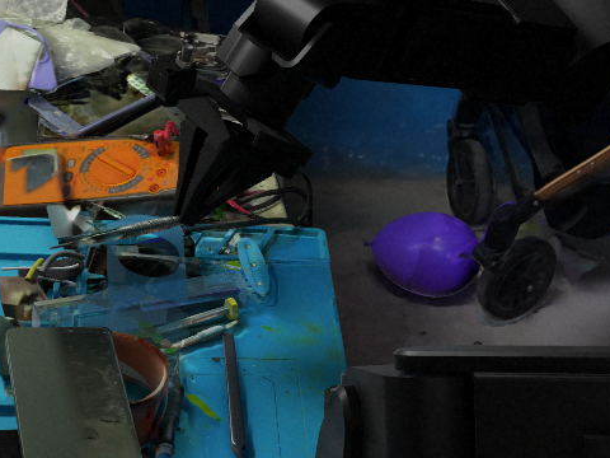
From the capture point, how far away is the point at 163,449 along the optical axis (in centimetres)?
95.5

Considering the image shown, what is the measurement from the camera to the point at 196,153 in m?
1.015

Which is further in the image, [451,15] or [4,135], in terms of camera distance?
[4,135]

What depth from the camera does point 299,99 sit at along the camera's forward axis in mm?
1006

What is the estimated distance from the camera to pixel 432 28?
1050mm

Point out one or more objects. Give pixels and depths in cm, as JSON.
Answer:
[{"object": "purple balloon", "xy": [420, 239], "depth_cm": 237.3}, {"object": "dark metal tweezers", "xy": [230, 387], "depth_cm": 102.7}, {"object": "blue protective film", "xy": [170, 288], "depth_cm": 108.5}]

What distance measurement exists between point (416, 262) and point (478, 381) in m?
1.775

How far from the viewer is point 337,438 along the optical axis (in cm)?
68.8

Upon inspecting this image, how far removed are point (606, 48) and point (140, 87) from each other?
448 millimetres

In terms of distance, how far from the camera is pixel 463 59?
1090mm

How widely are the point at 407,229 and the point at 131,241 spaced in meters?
1.266

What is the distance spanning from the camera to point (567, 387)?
0.581 m

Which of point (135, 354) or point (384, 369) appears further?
point (135, 354)

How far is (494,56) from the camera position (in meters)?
1.110

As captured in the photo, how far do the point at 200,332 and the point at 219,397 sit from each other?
6.8cm

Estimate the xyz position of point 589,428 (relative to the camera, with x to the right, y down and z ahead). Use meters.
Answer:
(0.123, 0.086, 0.576)

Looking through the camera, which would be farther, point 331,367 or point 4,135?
point 4,135

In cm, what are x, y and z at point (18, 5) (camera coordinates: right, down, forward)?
(-28.7, -22.3, 134.4)
